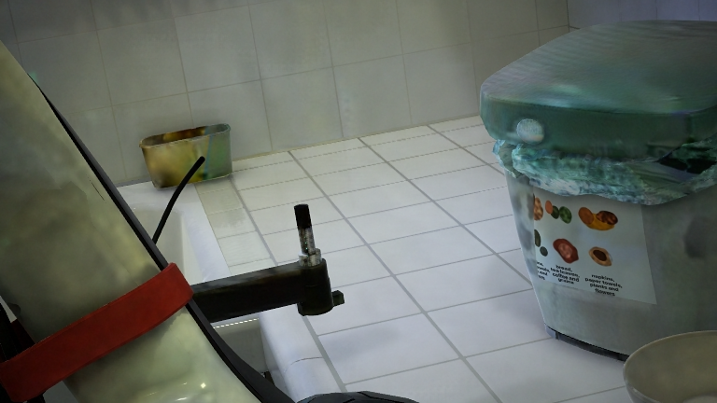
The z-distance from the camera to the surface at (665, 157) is 79.0 centimeters.
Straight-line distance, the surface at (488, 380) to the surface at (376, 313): 19.0 centimeters.
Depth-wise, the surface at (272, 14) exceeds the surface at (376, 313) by 62.6 centimeters.
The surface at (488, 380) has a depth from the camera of 90.4 centimeters.
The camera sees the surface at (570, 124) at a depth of 84.1 centimeters.
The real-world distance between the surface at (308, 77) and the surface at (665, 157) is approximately 99.8 centimeters.
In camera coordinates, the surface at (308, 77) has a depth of 173.2 centimeters.
